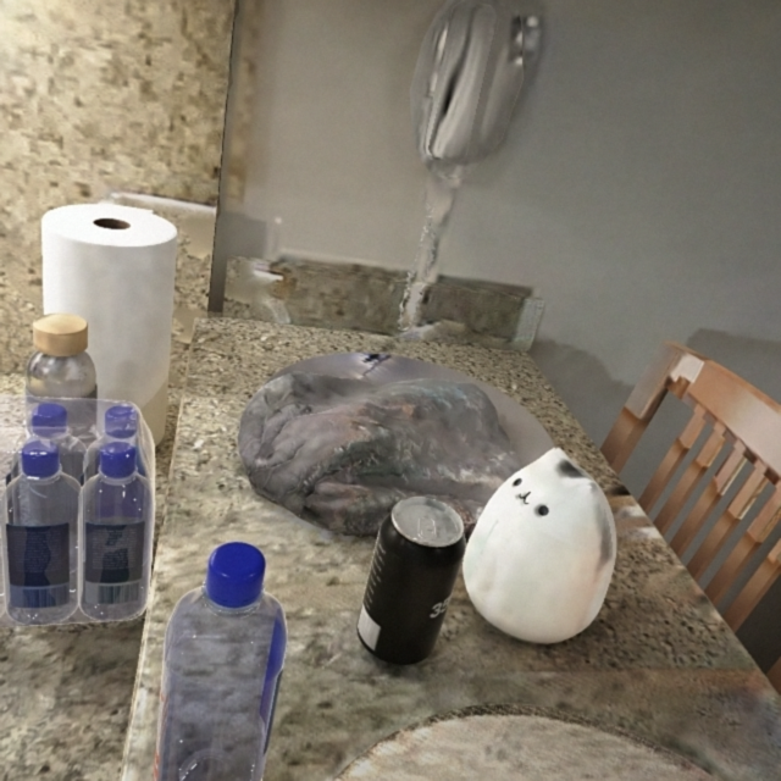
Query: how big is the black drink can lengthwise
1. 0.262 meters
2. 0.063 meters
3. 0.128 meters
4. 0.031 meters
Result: 3.
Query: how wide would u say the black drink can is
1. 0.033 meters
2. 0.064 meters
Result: 2.
